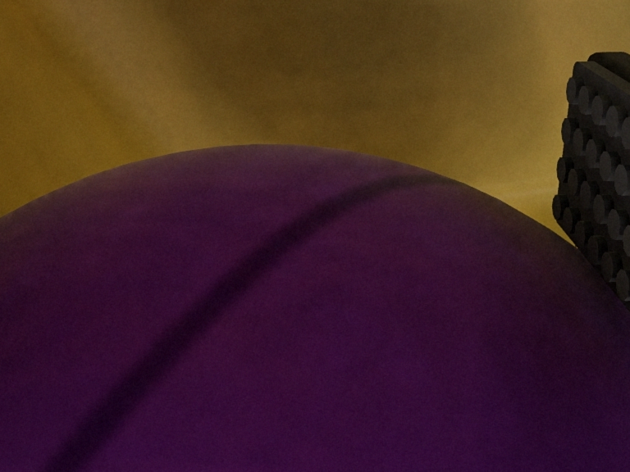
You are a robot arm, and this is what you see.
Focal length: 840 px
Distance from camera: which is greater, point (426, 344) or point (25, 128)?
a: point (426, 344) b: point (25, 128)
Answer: b
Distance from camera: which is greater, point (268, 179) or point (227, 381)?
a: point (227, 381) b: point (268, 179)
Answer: b
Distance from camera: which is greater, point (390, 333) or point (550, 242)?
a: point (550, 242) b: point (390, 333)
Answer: a
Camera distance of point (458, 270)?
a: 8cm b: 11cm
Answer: a
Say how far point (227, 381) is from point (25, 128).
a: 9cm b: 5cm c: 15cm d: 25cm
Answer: c
